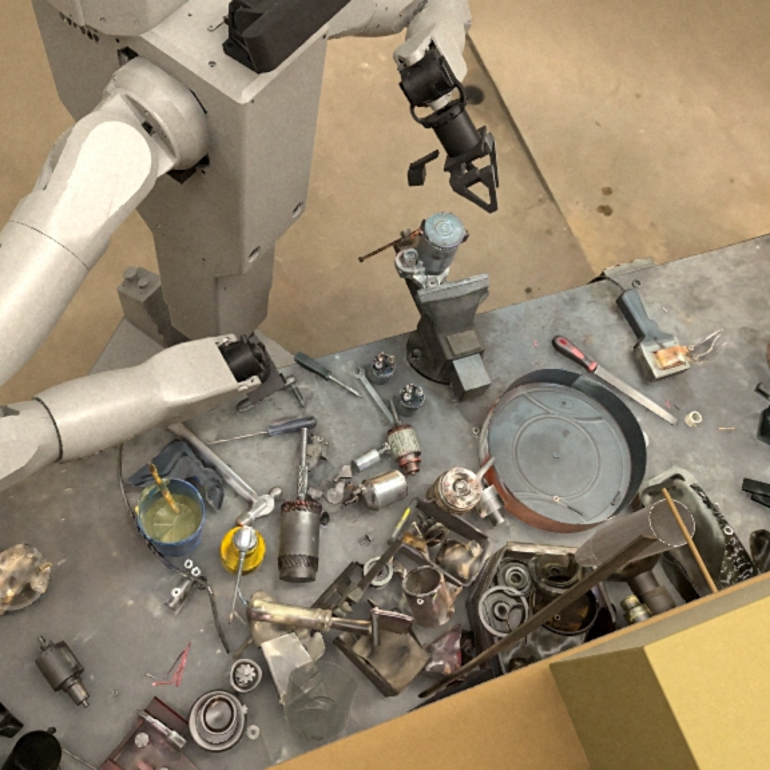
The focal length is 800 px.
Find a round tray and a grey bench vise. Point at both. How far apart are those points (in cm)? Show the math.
Round tray: at (575, 419), depth ≈ 162.0 cm
Grey bench vise: at (441, 317), depth ≈ 152.7 cm
Offset across the image ≈ 34.7 cm
Depth offset = 162.0 - 152.7 = 9.3 cm
Distance = √(offset across the image² + depth offset²) = √(34.7² + 9.3²) = 35.9 cm
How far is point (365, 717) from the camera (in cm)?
135.9
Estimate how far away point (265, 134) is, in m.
1.08
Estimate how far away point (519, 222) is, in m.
3.00
